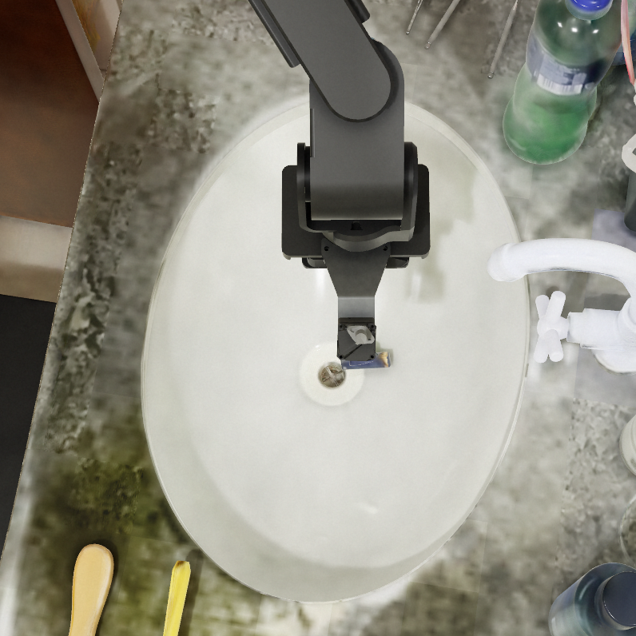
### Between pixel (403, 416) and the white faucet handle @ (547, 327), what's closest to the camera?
The white faucet handle @ (547, 327)

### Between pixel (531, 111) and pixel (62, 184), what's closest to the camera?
Pixel (531, 111)

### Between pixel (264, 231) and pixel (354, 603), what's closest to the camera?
Pixel (354, 603)

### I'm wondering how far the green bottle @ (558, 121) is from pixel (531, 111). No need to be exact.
0.02 m

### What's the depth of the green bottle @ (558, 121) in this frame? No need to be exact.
0.91 m

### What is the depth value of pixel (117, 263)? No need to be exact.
0.97 m

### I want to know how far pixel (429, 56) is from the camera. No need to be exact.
1.01 m

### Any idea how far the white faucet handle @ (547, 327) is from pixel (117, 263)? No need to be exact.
0.31 m

